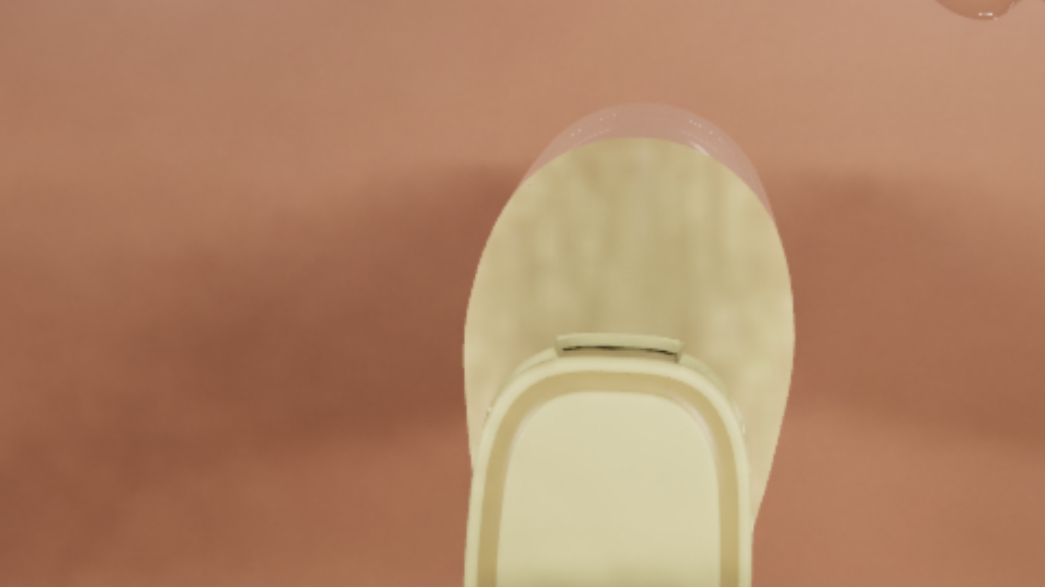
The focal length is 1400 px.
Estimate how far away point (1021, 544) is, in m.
0.44
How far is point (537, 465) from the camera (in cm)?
19.1
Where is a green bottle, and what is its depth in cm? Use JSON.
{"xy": [653, 292], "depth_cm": 21.7}
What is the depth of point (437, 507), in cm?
43.4
